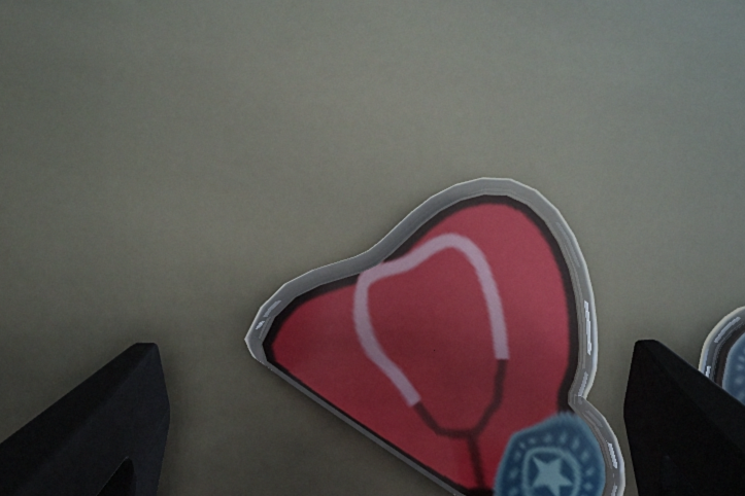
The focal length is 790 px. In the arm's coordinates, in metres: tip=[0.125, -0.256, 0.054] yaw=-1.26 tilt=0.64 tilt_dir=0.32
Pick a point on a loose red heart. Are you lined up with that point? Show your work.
Loose red heart: pixel (399, 334)
Spot straight below the gripper: (397, 365)
Gap right in the picture ≈ 0.001 m
Gap up in the picture ≈ 0.005 m
Picture right, in the arm's axes = (cos(yaw), sin(yaw)) = (cos(-1.26), sin(-1.26)) = (0.306, -0.952)
Picture up, in the arm's axes = (-sin(yaw), cos(yaw)) = (0.952, 0.306)
Move = gap right × picture right + gap up × picture up = 0.001 × (0.306, -0.952) + 0.005 × (0.952, 0.306) = (0.005, 0.001) m
Target = tip + move = (0.125, -0.256) + (0.005, 0.001) = (0.130, -0.255) m
Length of the move = √(0.005² + 0.001²) = 0.005 m
Lined up (within 0.02 m)? 0.005 < 0.02, so yes
